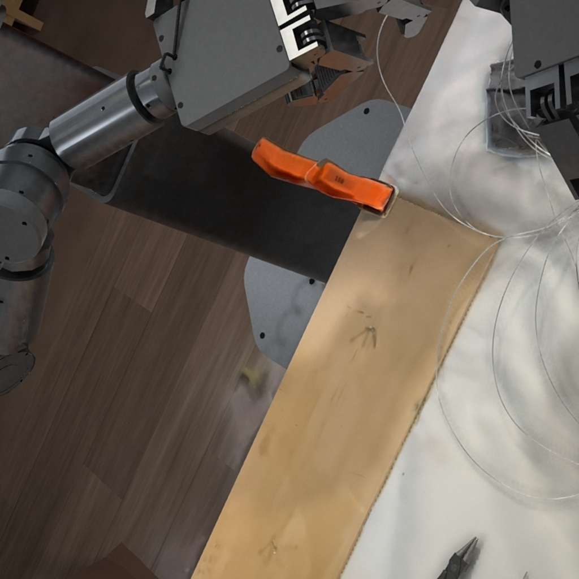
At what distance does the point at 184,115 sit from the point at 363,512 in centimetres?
37.8

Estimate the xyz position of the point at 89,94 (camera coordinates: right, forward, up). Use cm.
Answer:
(-21.1, 93.0, 20.6)

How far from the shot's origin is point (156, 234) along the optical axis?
2.470 meters

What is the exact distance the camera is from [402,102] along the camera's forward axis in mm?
2056

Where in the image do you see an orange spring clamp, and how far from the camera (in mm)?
(280,160), 879 mm

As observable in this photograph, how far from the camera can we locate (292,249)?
4.085 feet

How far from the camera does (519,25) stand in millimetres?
525

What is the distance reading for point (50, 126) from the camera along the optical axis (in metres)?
0.741

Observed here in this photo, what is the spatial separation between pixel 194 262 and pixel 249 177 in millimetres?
1249

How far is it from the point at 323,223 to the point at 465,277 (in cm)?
51.9

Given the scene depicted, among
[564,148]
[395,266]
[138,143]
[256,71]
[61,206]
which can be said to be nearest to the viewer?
[564,148]

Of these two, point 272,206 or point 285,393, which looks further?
point 272,206

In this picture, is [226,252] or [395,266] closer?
[395,266]

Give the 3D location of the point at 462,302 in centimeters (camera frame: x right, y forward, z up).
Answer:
(15.1, 76.6, -1.2)

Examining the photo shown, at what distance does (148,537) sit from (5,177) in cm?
172.0

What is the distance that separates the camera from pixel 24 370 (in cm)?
93.6

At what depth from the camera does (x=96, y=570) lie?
7.359 feet

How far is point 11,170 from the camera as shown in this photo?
0.713 meters
